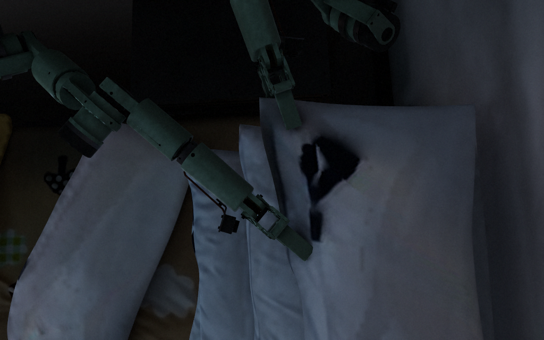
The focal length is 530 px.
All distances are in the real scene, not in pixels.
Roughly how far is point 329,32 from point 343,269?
131.0cm

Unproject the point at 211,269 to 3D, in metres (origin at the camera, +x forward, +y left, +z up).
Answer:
(1.010, 0.115, -0.188)

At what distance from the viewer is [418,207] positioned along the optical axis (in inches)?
28.76

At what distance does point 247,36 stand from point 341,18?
244 mm

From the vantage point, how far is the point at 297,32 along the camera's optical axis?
144.0 centimetres

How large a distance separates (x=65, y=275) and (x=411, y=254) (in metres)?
0.874

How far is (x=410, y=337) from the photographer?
0.687 metres

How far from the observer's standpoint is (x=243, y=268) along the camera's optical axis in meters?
0.940

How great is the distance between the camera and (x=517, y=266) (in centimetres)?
88.4

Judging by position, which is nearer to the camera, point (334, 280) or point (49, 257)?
point (334, 280)

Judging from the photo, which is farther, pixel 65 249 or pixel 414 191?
pixel 65 249

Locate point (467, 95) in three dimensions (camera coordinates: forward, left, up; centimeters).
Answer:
(107.4, -39.4, 15.1)

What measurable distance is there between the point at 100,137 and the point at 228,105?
78.4 cm

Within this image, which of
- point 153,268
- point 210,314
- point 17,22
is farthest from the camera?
point 17,22

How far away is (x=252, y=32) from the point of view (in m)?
0.711

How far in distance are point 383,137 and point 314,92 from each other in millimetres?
673

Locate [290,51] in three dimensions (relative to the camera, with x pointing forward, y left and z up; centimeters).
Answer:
(75.1, -2.7, 16.8)

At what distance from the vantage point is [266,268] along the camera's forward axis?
0.834 meters

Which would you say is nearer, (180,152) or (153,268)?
(180,152)

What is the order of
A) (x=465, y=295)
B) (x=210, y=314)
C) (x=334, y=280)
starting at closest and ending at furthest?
(x=334, y=280)
(x=465, y=295)
(x=210, y=314)

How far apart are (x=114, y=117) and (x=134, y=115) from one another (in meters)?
0.028

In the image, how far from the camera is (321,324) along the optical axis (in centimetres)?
70.1

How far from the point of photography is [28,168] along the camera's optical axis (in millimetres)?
1453
